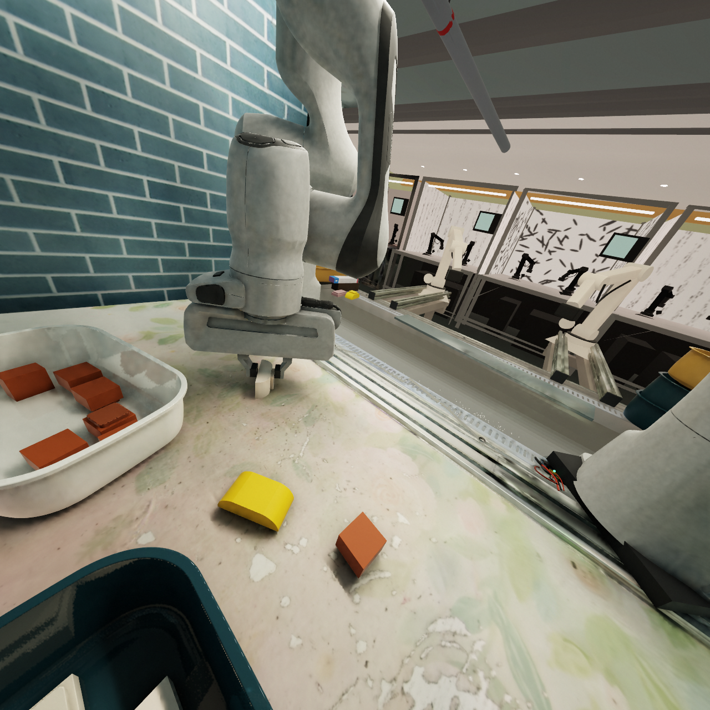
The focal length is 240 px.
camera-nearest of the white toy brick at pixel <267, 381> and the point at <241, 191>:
the point at <241, 191>
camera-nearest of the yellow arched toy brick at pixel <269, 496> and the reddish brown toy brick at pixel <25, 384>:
the yellow arched toy brick
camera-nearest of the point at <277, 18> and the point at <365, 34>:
the point at <365, 34>
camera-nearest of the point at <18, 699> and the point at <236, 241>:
the point at <18, 699>
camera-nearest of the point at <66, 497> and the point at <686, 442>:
the point at <66, 497>
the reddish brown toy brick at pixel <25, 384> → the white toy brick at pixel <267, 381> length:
27 cm
